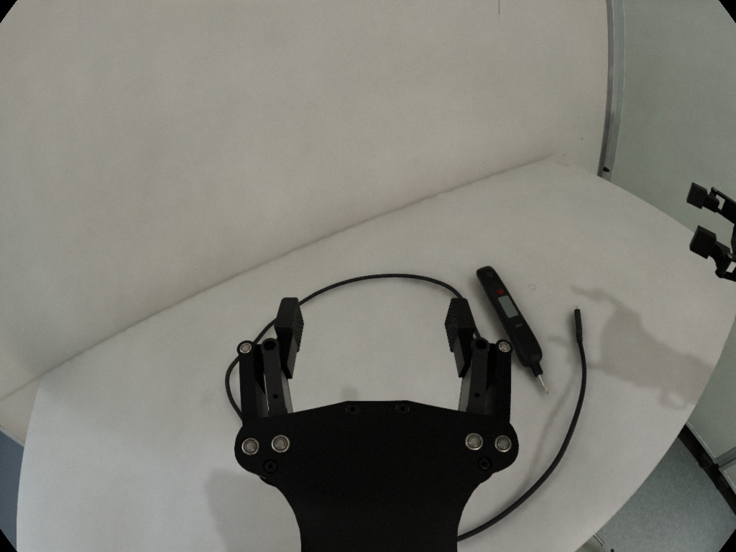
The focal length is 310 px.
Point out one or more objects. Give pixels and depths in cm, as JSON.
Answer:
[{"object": "black data cable", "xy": [497, 519], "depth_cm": 15.6}]

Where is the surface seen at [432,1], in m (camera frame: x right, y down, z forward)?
(0.091, -0.390, 0.306)

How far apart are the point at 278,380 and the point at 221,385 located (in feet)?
0.805

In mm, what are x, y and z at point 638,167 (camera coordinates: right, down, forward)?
(761, -304, 590)

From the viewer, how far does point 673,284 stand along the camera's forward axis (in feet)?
0.860

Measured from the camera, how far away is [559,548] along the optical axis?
5.02 inches

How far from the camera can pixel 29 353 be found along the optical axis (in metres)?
0.310

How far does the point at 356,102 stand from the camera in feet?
1.204

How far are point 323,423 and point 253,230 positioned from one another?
37.4cm

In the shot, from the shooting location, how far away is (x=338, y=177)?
0.421 m

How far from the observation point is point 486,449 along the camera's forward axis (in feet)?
0.262

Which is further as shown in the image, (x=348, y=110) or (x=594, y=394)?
(x=348, y=110)

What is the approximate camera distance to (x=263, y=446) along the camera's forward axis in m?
0.081

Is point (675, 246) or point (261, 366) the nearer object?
point (261, 366)

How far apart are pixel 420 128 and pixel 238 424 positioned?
1.488 feet

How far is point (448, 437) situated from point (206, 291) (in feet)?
1.440

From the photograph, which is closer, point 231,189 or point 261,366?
point 261,366

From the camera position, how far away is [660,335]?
22.4 cm
